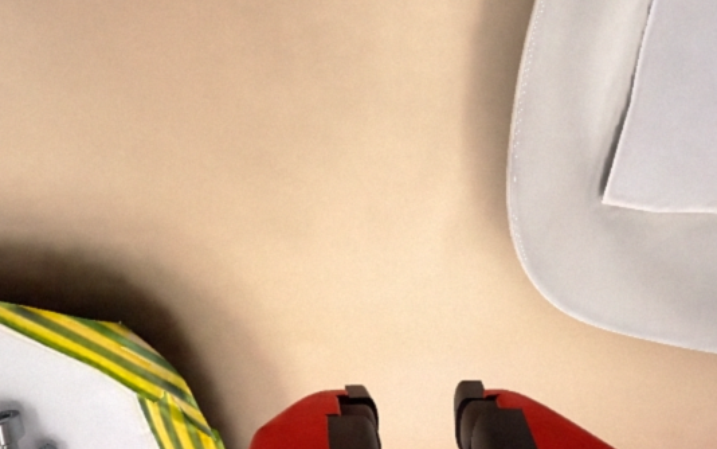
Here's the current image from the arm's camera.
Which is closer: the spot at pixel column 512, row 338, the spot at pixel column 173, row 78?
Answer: The spot at pixel column 173, row 78.
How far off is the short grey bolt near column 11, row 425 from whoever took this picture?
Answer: 20.2 centimeters.
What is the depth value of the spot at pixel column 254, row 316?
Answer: 21.4 centimeters.
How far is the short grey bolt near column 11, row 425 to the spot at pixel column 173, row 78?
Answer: 9.3 centimeters.
